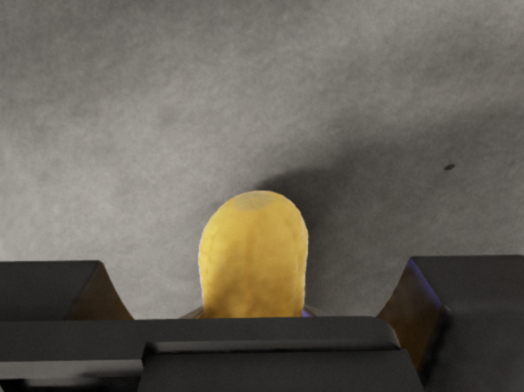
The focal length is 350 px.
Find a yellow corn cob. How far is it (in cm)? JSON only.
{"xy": [250, 244], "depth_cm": 11.9}
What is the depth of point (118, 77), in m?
0.152
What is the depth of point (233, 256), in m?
0.118
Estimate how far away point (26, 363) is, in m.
0.037
